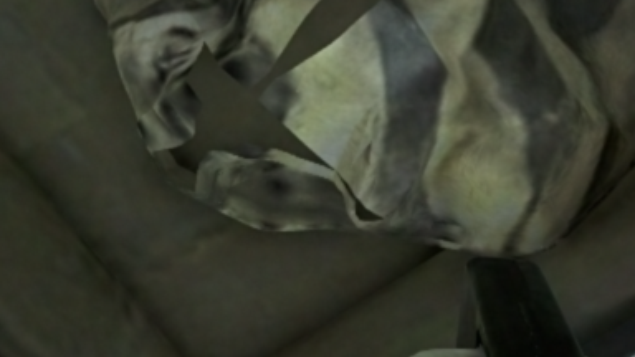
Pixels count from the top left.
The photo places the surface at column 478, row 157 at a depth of 33.0 cm.
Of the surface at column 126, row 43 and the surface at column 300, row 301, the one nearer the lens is the surface at column 126, row 43.
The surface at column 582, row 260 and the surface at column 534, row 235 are 1.9 cm apart.
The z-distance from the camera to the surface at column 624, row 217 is 35.8 cm.
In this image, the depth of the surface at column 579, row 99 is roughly 32.9 cm.
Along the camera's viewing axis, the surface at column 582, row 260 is 35.2 cm out.
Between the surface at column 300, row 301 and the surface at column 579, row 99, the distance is 15.1 cm.
